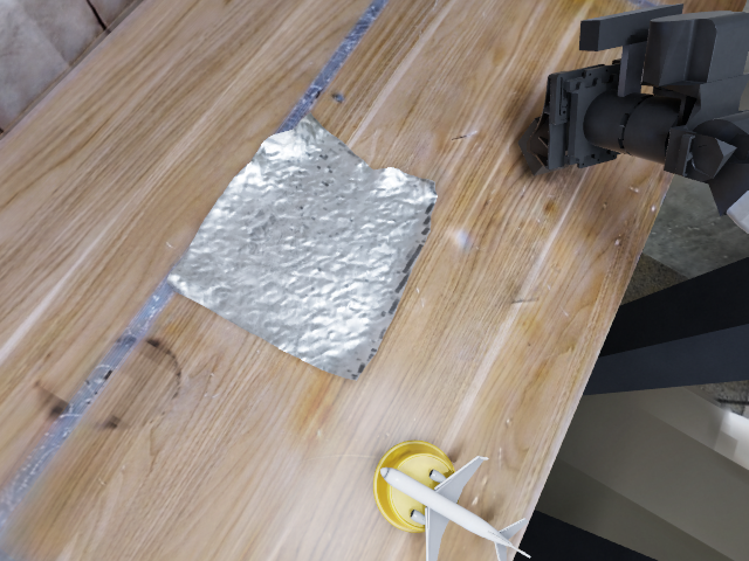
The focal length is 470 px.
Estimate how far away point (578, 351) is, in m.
0.560
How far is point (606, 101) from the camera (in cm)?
46.6
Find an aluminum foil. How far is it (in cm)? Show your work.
Location: (337, 224)
Opposite edges: (224, 191), (403, 291)
Size in pixels = √((403 − 224)² + (291 − 191)²) = 205 px
Real size ≈ 24.3 cm
Distance = focal length × real size / size in pixels = 470 × 24.3 / 205 = 55.7 cm
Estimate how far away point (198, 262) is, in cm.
53.6
